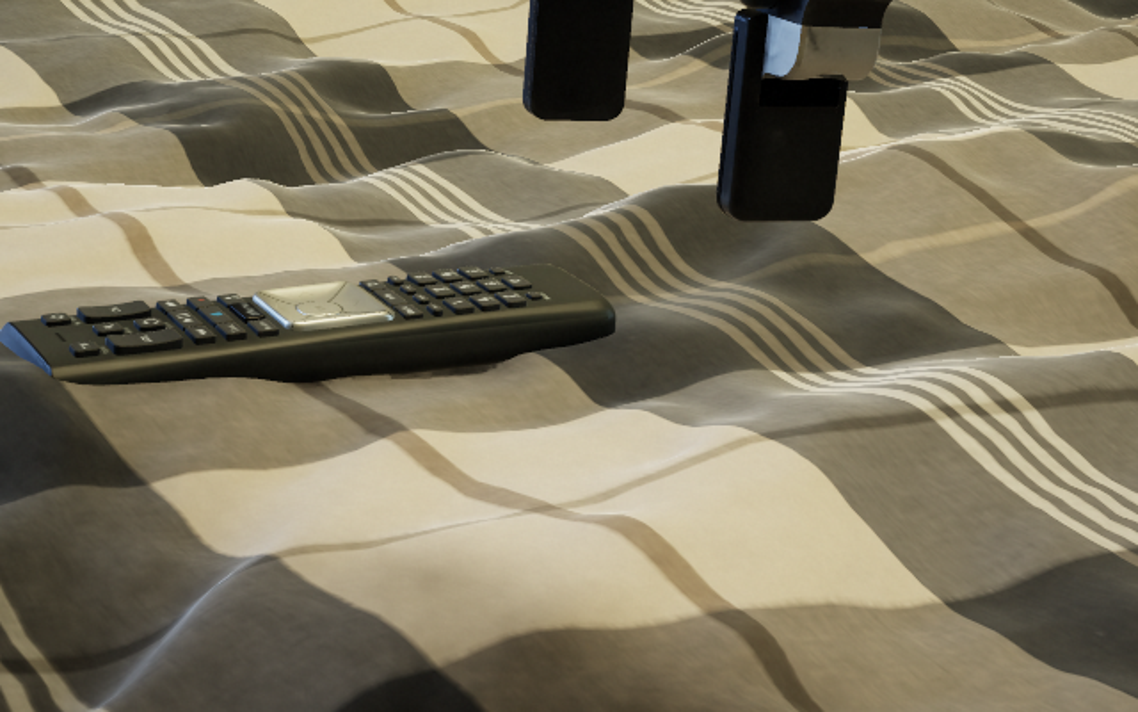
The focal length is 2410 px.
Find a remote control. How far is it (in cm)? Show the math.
Location: (251, 337)
Edges: (30, 362), (609, 302)
Apparent span = sqrt((609 - 30)^2 + (362 - 302)^2) = 582 px
True span: about 18.1 cm
Depth = focal length * true span / apparent span = 2410 * 18.1 / 582 = 75.0 cm
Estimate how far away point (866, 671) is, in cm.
54.1
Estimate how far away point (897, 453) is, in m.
0.661
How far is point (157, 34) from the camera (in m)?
1.162
